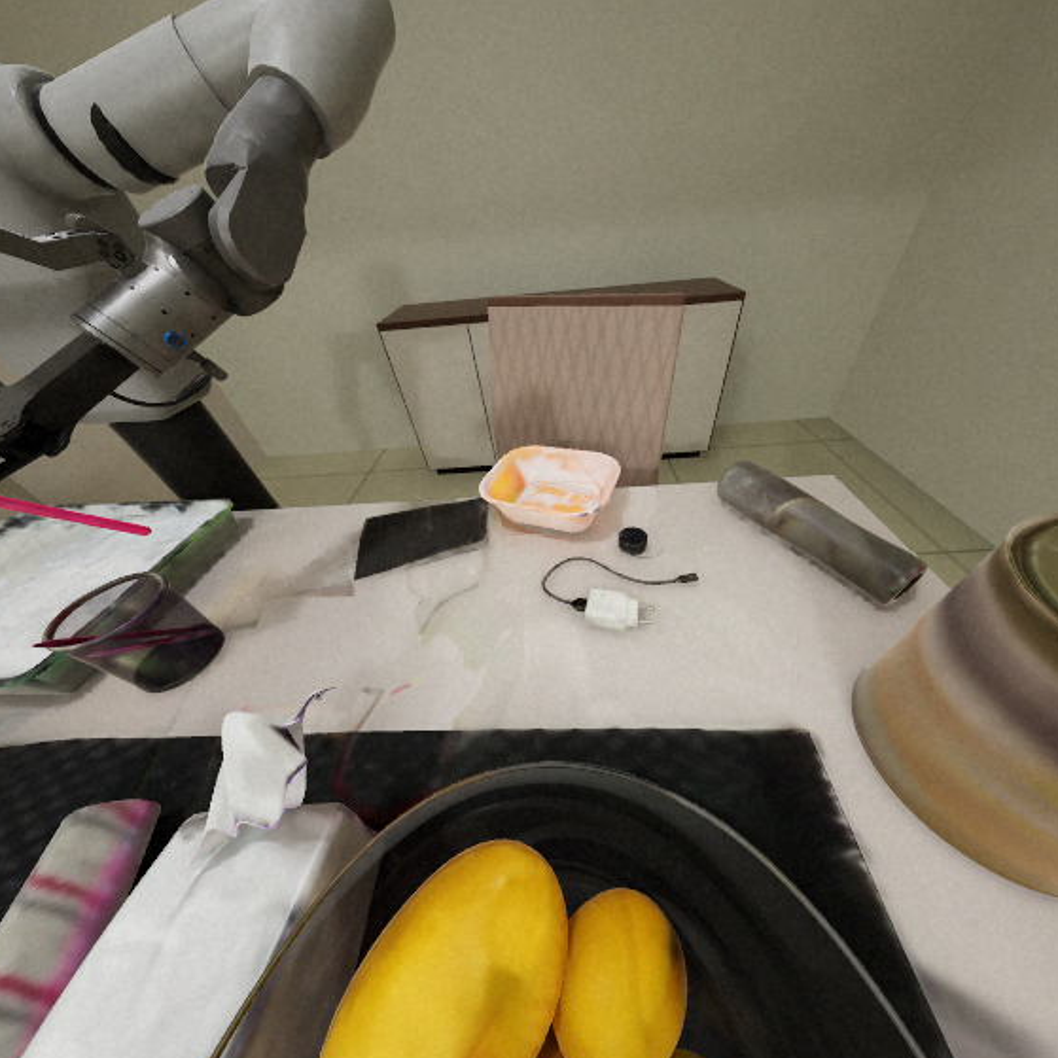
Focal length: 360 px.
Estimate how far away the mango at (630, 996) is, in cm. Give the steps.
Real size ≈ 6.1 cm
Edges: (562, 986), (686, 1005)
Size in pixels = sqrt((686 - 562)^2 + (1005 - 986)^2) = 125 px
Distance = focal length * real size / size in pixels = 360 * 6.1 / 125 = 17.6 cm
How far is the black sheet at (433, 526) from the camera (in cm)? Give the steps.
Real size ≈ 19.5 cm
Edges: (357, 550), (487, 511)
Size in pixels = sqrt((487 - 357)^2 + (550 - 511)^2) = 136 px
Distance = focal length * real size / size in pixels = 360 * 19.5 / 136 = 51.6 cm
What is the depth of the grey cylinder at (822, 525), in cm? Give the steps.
Real size ≈ 6.1 cm
Edges: (805, 554), (832, 509)
Size in pixels = sqrt((832 - 805)^2 + (554 - 509)^2) = 52 px
Distance = focal length * real size / size in pixels = 360 * 6.1 / 52 = 42.2 cm
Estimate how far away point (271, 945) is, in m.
0.181
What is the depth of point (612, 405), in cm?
92.9
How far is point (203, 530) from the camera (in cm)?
51.8
